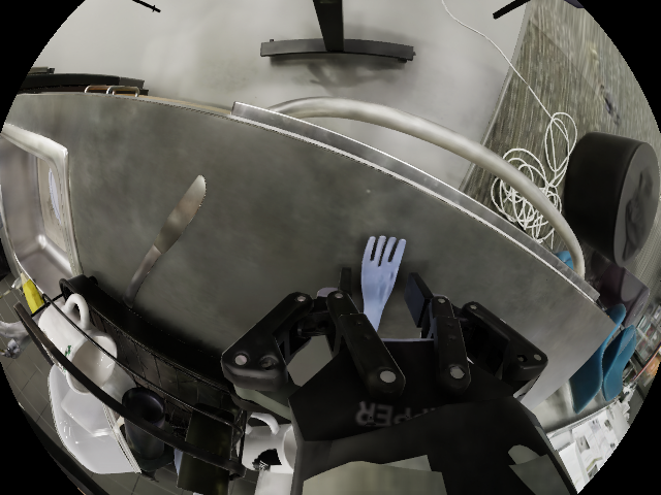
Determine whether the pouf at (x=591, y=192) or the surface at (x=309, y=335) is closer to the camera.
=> surface at (x=309, y=335)
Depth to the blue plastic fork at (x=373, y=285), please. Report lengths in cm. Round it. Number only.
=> 17
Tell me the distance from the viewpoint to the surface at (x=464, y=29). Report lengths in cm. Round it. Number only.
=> 62
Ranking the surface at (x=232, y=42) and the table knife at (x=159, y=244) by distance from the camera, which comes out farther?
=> surface at (x=232, y=42)
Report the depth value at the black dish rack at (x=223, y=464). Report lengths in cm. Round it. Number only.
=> 12
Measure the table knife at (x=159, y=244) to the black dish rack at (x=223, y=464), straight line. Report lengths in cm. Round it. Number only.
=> 19
